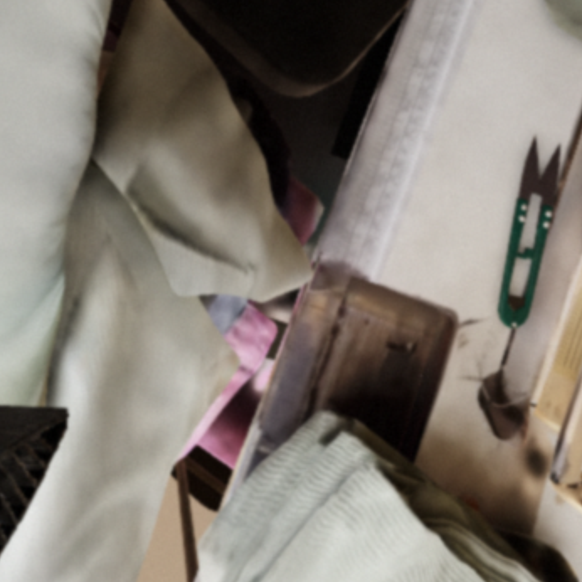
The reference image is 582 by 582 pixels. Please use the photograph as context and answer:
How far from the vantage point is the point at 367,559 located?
39.0cm

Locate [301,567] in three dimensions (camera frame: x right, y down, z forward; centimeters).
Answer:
(0.9, 13.5, 39.2)

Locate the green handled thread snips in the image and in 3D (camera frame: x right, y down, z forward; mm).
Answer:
(532, 184), at (163, -71, 452)

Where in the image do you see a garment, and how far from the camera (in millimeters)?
(148,148), 291 millimeters

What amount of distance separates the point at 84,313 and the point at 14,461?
0.147m

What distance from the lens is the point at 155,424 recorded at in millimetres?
345

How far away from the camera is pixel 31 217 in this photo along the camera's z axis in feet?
0.886

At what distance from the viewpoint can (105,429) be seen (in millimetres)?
307

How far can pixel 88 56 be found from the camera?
26.5 cm

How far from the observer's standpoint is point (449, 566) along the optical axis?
0.410m

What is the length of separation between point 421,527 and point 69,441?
18.9cm

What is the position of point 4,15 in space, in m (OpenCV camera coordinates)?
(-0.105, -0.102, 0.257)

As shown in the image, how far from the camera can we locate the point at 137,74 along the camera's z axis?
28.8 centimetres

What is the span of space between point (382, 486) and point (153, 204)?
196 millimetres

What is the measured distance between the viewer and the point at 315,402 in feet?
1.554
